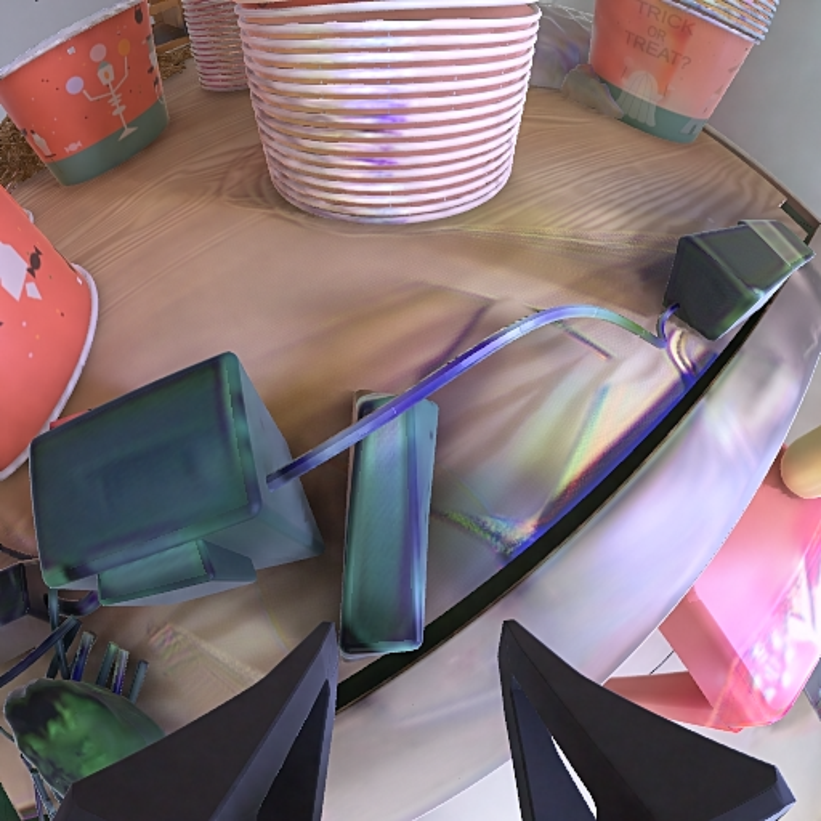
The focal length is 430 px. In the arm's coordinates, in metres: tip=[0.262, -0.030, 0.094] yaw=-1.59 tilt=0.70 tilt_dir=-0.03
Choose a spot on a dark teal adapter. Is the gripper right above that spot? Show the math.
Dark teal adapter: at (279, 477)
Where the gripper would land: (416, 635)
Error right in the picture: about -0.035 m
Error up in the picture: about 0.039 m
Picture right, in the arm's axes = (cos(yaw), sin(yaw)) = (cos(-1.59), sin(-1.59)) = (-0.019, -1.000)
Picture up, in the arm's axes = (-sin(yaw), cos(yaw)) = (1.000, -0.019)
Move = error right * picture right + error up * picture up = -0.035 * (-0.019, -1.000) + 0.039 * (1.000, -0.019) = (0.040, 0.034) m
New position = tip + move = (0.262, -0.030) + (0.040, 0.034) = (0.302, 0.004) m
Distance to move = sqrt(0.040^2 + 0.034^2) = 0.052 m
Lined up (within 0.02 m)? 0.052 >= 0.02, so no
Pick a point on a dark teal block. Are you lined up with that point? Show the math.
Dark teal block: at (377, 473)
Where the gripper would land: (416, 635)
Error right in the picture: about -0.012 m
Error up in the picture: about 0.050 m
Picture right, in the arm's axes = (cos(yaw), sin(yaw)) = (cos(-1.59), sin(-1.59)) = (-0.019, -1.000)
Picture up, in the arm's axes = (-sin(yaw), cos(yaw)) = (1.000, -0.019)
Move = error right * picture right + error up * picture up = -0.012 * (-0.019, -1.000) + 0.050 * (1.000, -0.019) = (0.050, 0.011) m
New position = tip + move = (0.262, -0.030) + (0.050, 0.011) = (0.312, -0.019) m
Distance to move = sqrt(0.050^2 + 0.011^2) = 0.051 m
Lined up (within 0.02 m)? 0.051 >= 0.02, so no
